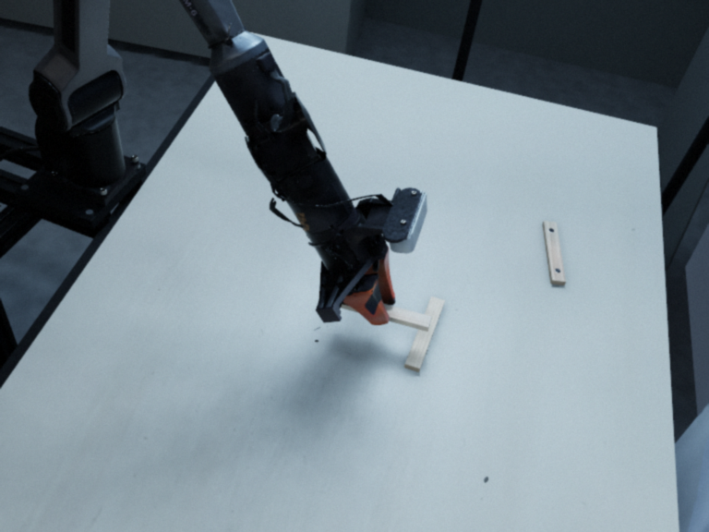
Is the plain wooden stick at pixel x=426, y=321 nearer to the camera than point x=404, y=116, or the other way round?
Checking point x=404, y=116 against the plain wooden stick at pixel x=426, y=321, the one with less depth is the plain wooden stick at pixel x=426, y=321.
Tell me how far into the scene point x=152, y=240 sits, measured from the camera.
The estimated depth of point x=152, y=240 from the camera is 0.933 meters.
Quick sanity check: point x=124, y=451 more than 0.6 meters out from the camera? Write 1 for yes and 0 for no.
1
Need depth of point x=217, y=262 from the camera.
In this image, the depth of point x=217, y=262 is roughly 0.920 meters.
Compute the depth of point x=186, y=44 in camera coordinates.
Point x=186, y=44 lies at roughly 2.448 meters from the camera.
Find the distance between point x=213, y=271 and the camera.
In camera coordinates, point x=213, y=271 has a depth of 0.910 meters.
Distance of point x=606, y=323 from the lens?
From the viewpoint of this photo, point x=606, y=323 is 0.922 meters away.
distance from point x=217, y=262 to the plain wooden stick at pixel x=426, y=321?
A straight line from point x=217, y=262 to the plain wooden stick at pixel x=426, y=321 would be 0.270 meters long.
